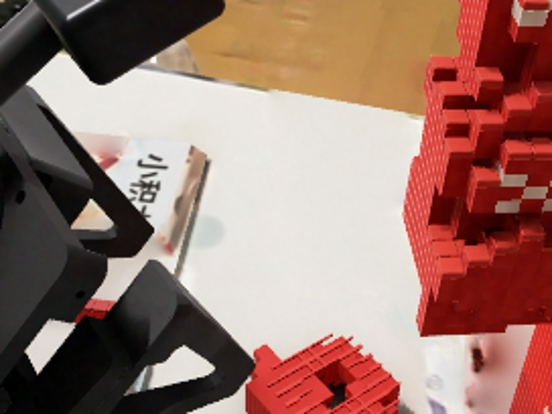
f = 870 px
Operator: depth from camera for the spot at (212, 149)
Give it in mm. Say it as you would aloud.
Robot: Five hundred sixty-six millimetres.
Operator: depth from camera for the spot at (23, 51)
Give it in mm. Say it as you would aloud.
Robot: Two hundred thirty-three millimetres.
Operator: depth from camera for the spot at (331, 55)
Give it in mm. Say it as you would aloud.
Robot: One thousand two hundred seventy-six millimetres.
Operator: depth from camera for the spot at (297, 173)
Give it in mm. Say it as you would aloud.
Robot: Five hundred forty-nine millimetres.
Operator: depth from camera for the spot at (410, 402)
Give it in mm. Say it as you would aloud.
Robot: Four hundred fourteen millimetres.
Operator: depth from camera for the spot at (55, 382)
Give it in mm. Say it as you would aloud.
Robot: Two hundred forty-seven millimetres.
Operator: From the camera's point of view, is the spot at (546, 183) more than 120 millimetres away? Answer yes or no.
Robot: Yes.
